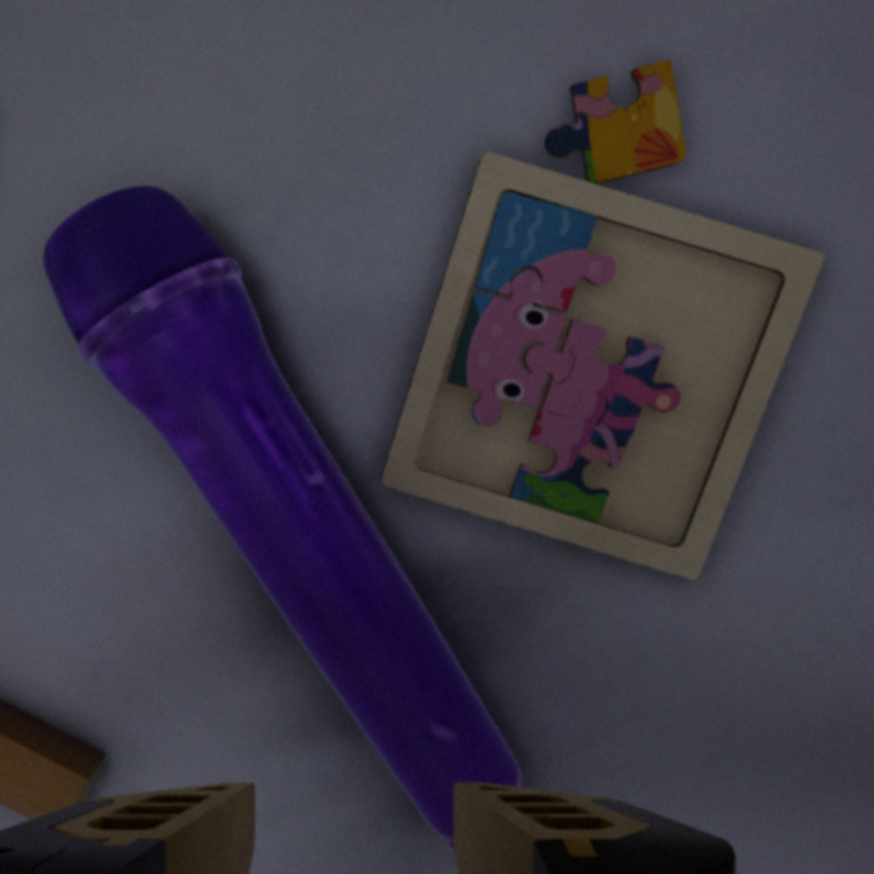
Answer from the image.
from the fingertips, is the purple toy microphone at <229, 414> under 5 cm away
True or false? false
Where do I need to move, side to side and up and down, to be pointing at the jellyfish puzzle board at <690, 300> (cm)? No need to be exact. 10 cm to the right, 12 cm up
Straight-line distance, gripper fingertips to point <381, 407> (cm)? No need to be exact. 12 cm
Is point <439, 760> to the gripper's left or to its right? right
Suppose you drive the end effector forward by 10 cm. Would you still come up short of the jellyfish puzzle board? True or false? false
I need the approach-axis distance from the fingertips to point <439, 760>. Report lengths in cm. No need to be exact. 5 cm
